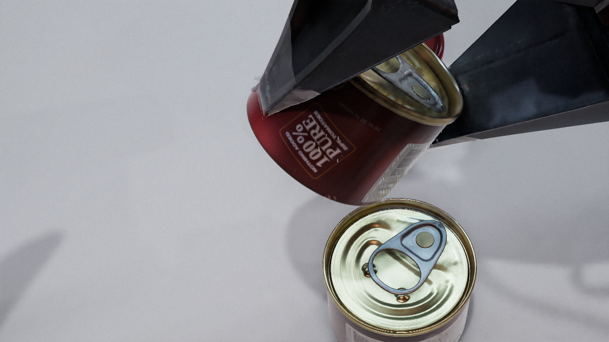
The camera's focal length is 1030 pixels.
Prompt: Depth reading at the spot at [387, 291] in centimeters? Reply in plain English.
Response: 36.1 centimeters from the camera.

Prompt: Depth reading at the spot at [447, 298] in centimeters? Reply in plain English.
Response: 36.0 centimeters from the camera.

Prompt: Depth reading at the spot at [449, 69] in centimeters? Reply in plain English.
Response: 32.0 centimeters from the camera.

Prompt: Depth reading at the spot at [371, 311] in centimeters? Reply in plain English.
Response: 35.9 centimeters from the camera.

